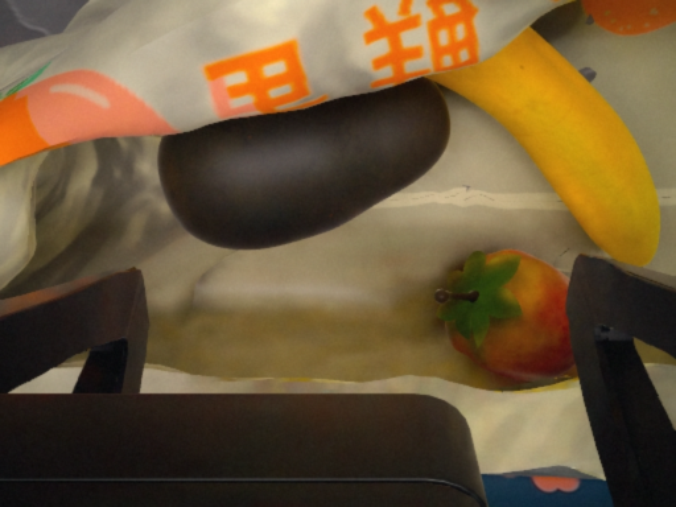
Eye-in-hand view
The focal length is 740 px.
Give me the in-plane correction for aiming the gripper at the yellow banana at pixel x=581, y=118. right by 6.8 cm, up by 0.8 cm
Determine the lateral and vertical displacement of the end effector required to align it with point x=442, y=358 in the end effector's frame. right by 3.6 cm, down by 9.5 cm
What left/right and up/down correction puts point x=598, y=23 dead ahead of the jaws? right by 7.6 cm, up by 3.1 cm
How far does the hand have to reach forward to get level with the yellow banana at pixel x=581, y=118? approx. 9.1 cm
